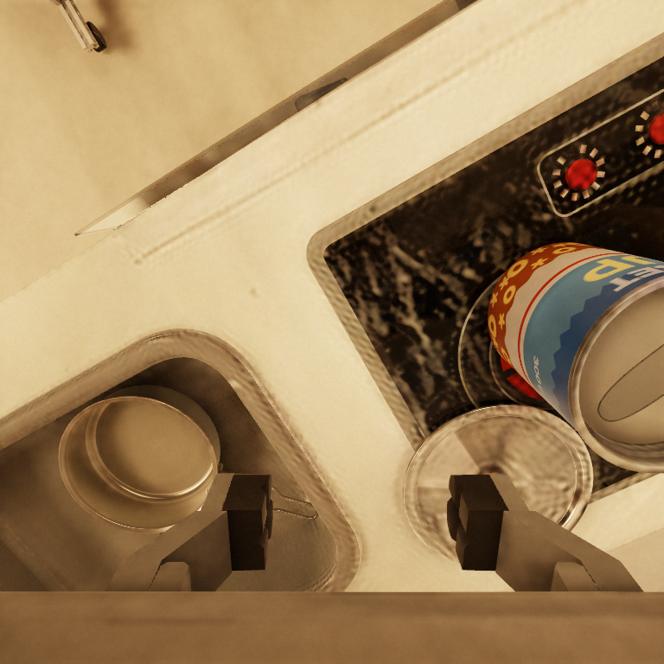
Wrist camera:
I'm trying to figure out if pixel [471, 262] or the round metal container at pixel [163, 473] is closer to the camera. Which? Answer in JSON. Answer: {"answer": "pixel [471, 262]"}
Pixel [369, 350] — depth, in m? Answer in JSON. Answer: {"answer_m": 0.220}
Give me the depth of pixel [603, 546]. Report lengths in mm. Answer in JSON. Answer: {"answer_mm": 260}
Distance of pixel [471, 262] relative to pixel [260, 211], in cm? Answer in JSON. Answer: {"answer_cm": 9.7}
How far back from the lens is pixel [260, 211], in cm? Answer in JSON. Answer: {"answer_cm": 20.5}
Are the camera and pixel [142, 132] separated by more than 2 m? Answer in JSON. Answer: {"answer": false}
